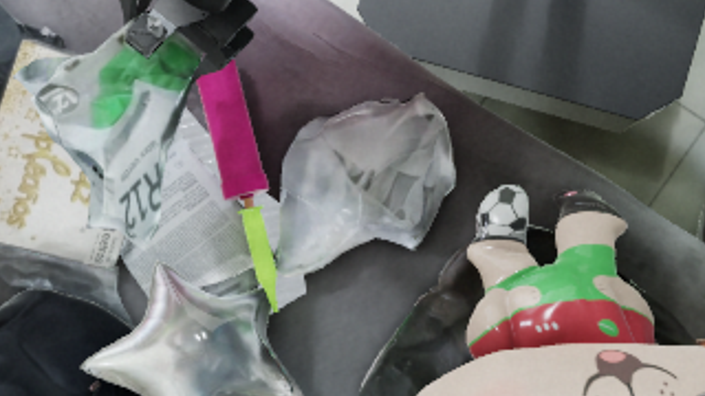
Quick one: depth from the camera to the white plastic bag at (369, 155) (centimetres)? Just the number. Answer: 94.7
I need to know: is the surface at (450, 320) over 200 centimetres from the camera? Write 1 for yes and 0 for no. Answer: 0
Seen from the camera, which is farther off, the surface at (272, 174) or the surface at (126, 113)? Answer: surface at (272, 174)
